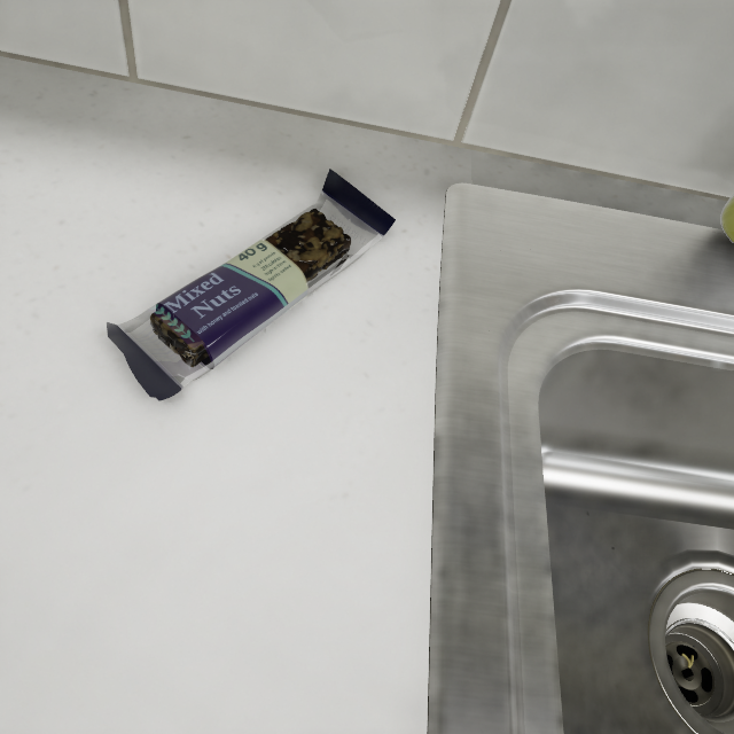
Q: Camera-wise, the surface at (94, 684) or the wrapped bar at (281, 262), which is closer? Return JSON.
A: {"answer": "surface at (94, 684)"}
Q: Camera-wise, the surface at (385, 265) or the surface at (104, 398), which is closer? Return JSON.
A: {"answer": "surface at (104, 398)"}
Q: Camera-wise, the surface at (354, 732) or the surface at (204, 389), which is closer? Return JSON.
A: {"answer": "surface at (354, 732)"}
